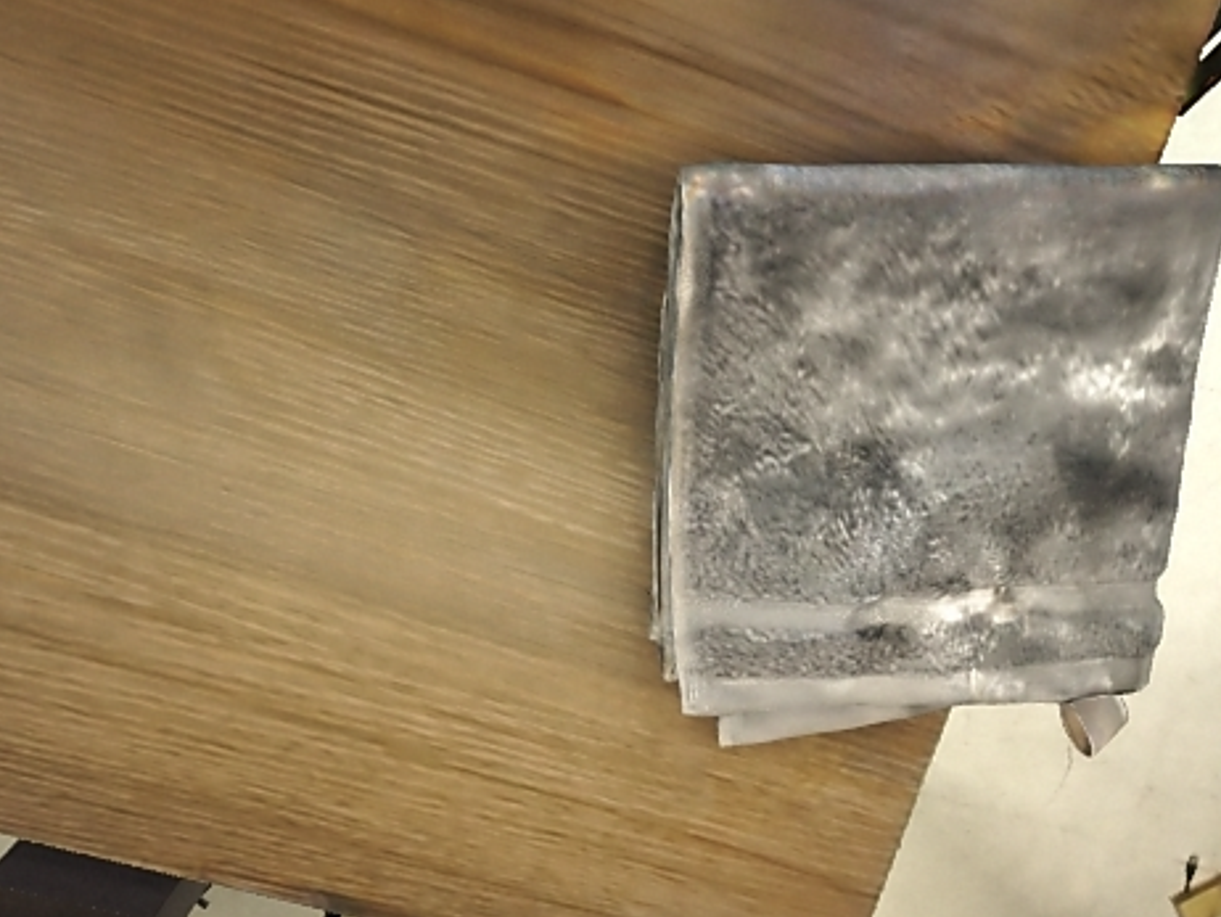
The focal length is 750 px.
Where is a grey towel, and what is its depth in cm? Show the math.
Pixel: (831, 424)
Endpoints: (934, 710), (953, 163)
Span in the image = √((953 − 934)² + (710 − 163)²) = 547 px
Actual span ≈ 16.5 cm
Depth = focal length × actual span / span in the image = 750 × 16.5 / 547 = 22.6 cm
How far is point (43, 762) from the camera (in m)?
0.24
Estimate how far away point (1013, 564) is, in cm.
23.3
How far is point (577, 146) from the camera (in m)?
0.23
